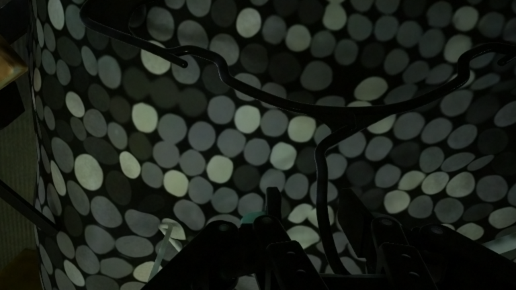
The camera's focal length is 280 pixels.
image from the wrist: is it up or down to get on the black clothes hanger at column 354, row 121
Up.
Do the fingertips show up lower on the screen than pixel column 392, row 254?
No.
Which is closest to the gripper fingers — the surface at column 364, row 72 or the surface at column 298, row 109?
The surface at column 298, row 109.
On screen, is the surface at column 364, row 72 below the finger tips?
No.
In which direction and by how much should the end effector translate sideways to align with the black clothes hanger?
Right by 3.3 cm.
